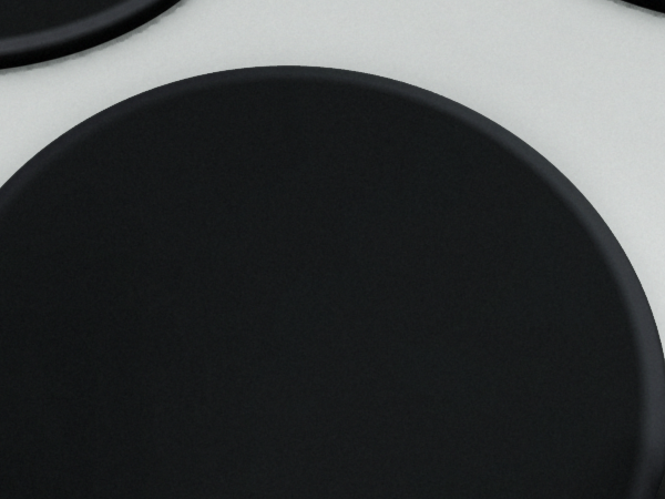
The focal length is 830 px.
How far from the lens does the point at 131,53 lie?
162 mm

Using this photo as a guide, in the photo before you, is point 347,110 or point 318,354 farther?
point 347,110

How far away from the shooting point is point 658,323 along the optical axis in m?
0.14

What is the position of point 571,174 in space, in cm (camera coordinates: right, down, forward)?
(4.3, -1.3, 15.1)

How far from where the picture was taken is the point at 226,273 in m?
0.13

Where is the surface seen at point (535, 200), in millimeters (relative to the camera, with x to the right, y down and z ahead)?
(34, -8, 141)

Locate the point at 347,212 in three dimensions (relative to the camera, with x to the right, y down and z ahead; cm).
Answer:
(0.2, -0.6, 13.8)

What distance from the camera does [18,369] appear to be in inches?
4.70

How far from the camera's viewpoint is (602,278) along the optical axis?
0.13 meters

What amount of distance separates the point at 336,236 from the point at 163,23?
6.4 cm

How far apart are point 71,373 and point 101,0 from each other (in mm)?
80

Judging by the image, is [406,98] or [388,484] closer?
[388,484]

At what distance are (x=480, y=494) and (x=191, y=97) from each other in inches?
3.31

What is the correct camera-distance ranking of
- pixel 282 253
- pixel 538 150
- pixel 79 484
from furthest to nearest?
pixel 538 150, pixel 282 253, pixel 79 484

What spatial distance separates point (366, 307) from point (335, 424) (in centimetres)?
2.0

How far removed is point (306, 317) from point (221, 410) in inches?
0.77

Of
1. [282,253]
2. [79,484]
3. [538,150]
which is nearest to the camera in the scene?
[79,484]

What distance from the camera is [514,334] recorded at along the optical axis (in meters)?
0.13

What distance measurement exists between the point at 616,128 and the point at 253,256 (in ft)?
0.24

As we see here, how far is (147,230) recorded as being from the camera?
0.13m

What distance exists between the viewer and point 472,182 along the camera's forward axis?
0.14 meters

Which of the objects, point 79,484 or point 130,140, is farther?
point 130,140

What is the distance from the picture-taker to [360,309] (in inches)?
5.04
